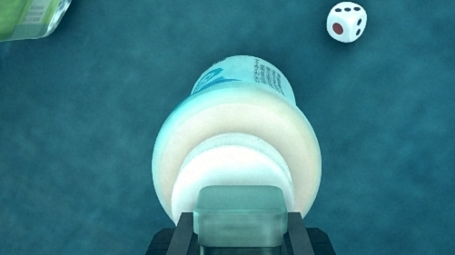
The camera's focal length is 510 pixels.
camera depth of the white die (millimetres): 288
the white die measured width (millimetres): 23
